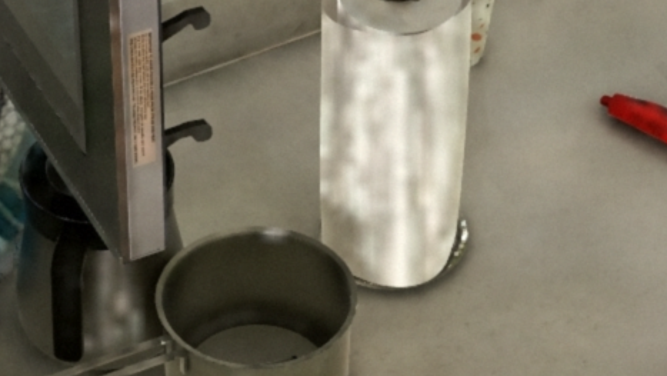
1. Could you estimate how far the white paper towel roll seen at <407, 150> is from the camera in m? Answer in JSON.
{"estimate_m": 2.19}
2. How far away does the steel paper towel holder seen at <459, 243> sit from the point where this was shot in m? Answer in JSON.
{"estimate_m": 2.33}
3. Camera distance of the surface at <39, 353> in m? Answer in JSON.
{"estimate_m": 2.23}
